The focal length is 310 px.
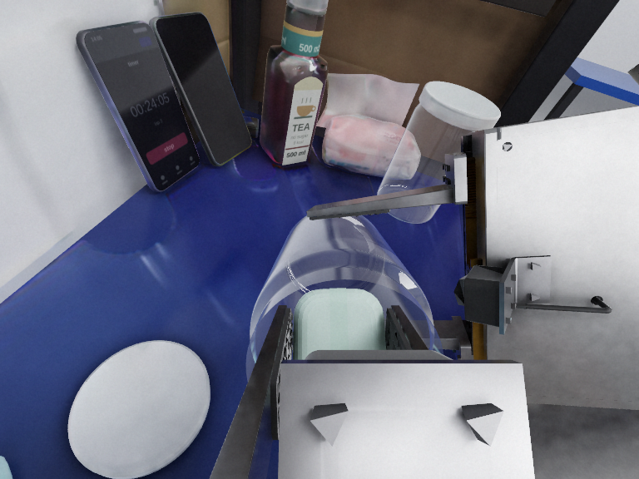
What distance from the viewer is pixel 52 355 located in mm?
217

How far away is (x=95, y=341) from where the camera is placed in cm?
22.9

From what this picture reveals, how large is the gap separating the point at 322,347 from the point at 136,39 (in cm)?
32.6

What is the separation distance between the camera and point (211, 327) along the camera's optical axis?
256 mm

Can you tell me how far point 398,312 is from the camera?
5.42 inches

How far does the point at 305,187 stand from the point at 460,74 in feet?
0.945

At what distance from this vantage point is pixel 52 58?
9.40 inches

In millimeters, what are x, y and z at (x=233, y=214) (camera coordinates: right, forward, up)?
(-98, 348, 29)

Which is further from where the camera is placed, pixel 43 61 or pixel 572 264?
pixel 43 61

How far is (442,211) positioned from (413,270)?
0.138 m

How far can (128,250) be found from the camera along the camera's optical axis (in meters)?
0.287

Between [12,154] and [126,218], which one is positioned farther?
[126,218]

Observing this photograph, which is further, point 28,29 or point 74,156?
point 74,156

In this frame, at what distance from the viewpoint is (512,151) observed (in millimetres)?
154

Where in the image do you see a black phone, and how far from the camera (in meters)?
(191, 47), 0.344 meters

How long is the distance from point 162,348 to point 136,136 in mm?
208

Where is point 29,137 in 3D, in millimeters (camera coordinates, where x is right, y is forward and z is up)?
(-229, 243, 81)

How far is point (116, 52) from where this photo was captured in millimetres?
272
